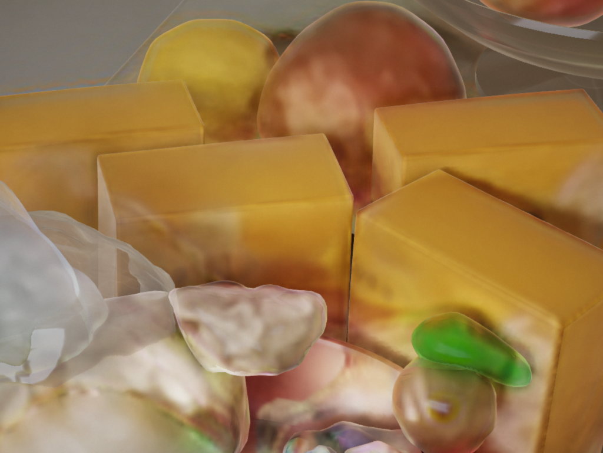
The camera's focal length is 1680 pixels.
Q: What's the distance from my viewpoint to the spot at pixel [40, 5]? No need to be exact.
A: Estimated at 195 centimetres.
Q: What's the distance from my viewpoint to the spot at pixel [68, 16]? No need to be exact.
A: Estimated at 193 centimetres.
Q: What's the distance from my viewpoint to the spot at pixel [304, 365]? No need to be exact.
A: Estimated at 63 centimetres.
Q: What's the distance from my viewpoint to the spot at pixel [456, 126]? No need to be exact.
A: Estimated at 66 centimetres.
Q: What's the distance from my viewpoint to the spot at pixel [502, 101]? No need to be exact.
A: Estimated at 68 centimetres.
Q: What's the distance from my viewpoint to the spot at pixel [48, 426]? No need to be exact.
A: Estimated at 54 centimetres.
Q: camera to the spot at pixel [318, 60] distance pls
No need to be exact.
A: It's 71 centimetres away.
